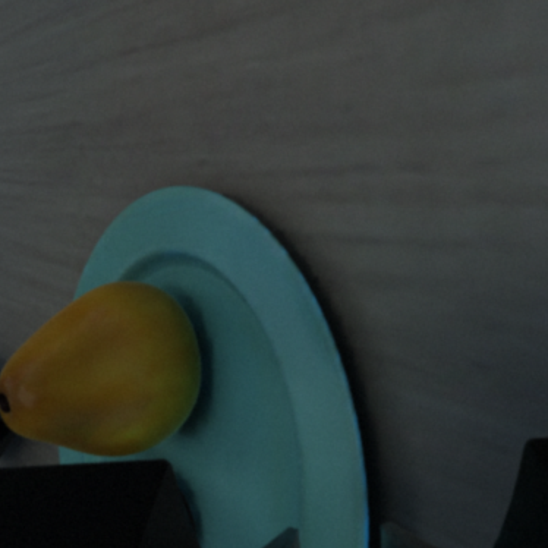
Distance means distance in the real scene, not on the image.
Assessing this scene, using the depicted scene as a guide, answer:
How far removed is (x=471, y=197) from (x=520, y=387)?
0.059 m

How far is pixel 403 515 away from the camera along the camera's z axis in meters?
0.200

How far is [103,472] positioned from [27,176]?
1.514 ft

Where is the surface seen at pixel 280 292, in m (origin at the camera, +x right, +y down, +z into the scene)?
(0.003, 0.007, 0.226)

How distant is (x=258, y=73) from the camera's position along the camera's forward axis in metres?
0.259

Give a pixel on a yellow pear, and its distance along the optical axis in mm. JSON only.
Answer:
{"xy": [88, 374], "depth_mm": 233}

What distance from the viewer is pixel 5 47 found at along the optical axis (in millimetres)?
513

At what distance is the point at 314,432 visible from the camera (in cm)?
21.2

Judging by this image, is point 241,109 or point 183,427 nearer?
point 241,109

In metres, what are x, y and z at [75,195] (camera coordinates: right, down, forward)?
(-0.132, -0.053, 0.398)

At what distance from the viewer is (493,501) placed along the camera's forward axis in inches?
6.93

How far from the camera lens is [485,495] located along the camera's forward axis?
178 millimetres

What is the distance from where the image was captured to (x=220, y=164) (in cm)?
27.9

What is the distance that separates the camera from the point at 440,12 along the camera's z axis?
0.190 m

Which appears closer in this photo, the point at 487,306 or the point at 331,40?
the point at 487,306

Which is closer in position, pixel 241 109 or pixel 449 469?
pixel 449 469

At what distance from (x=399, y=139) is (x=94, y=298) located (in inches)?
5.61
